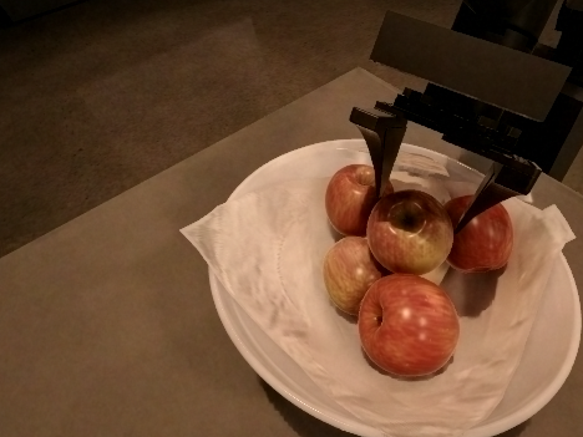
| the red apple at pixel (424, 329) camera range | 28.3 centimeters |
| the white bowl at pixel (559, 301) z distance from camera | 30.0 centimeters |
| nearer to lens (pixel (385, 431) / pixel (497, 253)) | pixel (385, 431) |
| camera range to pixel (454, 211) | 34.7 centimeters |
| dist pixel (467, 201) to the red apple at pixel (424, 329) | 13.7 centimeters |
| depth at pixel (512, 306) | 33.4 centimeters |
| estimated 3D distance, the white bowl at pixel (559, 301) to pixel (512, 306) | 4.2 centimeters |
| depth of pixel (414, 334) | 28.2 centimeters |
